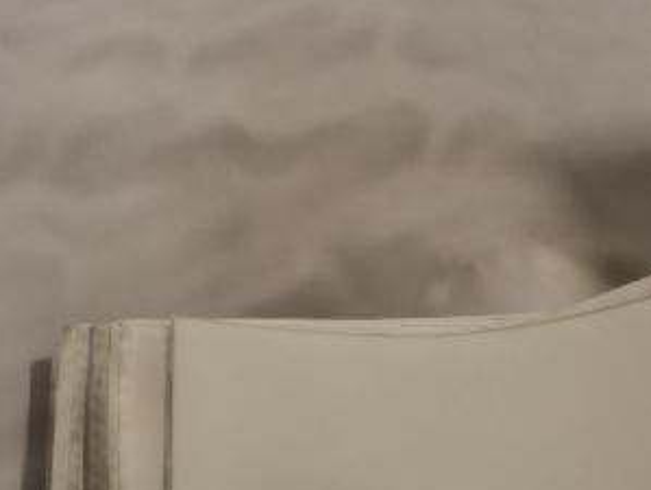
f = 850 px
**which is nearer, the spot at (249, 149) or the spot at (173, 327)
Options: the spot at (173, 327) | the spot at (249, 149)**
the spot at (173, 327)

**is the camera less than 10 cm away from the spot at (218, 142)
Options: No | Yes**
No

**What's the depth to the spot at (473, 210)?
Options: 46.8 cm | 26.3 cm**
26.3 cm

**Camera-to-spot at (584, 38) range?
Options: 15.0 cm | 29.2 cm | 57.1 cm | 7.7 cm**
29.2 cm

